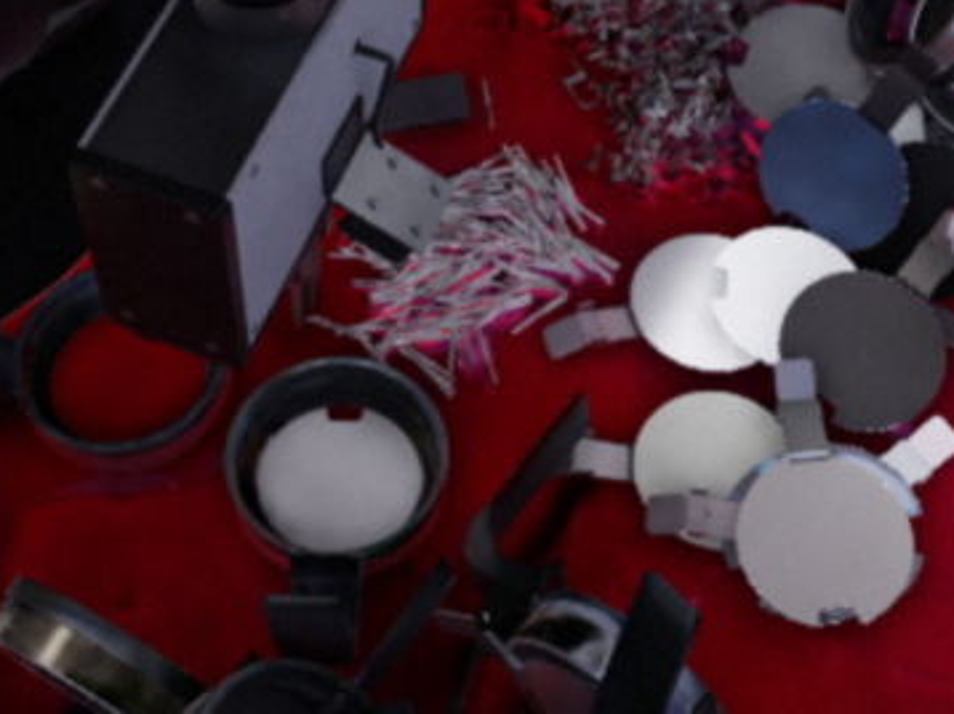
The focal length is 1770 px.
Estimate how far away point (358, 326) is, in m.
0.624
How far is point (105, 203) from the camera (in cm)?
45.8
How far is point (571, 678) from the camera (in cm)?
49.2
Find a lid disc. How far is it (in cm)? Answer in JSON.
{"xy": [830, 518], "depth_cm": 57.2}
